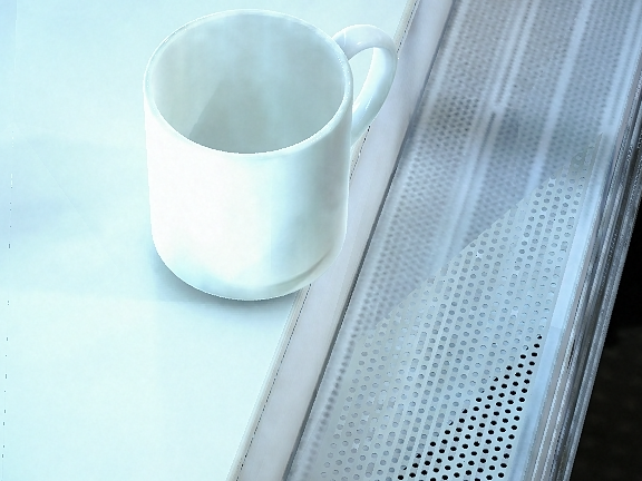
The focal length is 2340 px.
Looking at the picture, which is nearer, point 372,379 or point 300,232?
point 300,232

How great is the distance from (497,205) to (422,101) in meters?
0.090

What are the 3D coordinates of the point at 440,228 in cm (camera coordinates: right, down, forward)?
(6.8, -0.7, 132.0)

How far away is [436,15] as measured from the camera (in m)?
1.388

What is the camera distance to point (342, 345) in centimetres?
126.3

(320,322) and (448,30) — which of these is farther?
(448,30)

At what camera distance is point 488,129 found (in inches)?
53.96

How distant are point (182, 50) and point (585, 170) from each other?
381 mm

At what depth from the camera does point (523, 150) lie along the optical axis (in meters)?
1.360

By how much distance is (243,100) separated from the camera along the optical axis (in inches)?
42.59

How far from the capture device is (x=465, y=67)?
4.605 ft

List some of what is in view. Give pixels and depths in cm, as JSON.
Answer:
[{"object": "white mug", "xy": [245, 203], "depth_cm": 100.4}]

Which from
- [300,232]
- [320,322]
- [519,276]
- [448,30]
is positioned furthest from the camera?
[448,30]

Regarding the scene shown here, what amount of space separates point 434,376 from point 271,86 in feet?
0.798

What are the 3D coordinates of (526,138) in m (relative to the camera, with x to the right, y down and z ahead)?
(0.120, -0.060, 1.367)

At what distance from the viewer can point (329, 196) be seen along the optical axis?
3.374ft

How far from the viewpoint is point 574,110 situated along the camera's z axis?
4.535 feet

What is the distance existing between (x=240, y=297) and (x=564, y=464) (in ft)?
1.925
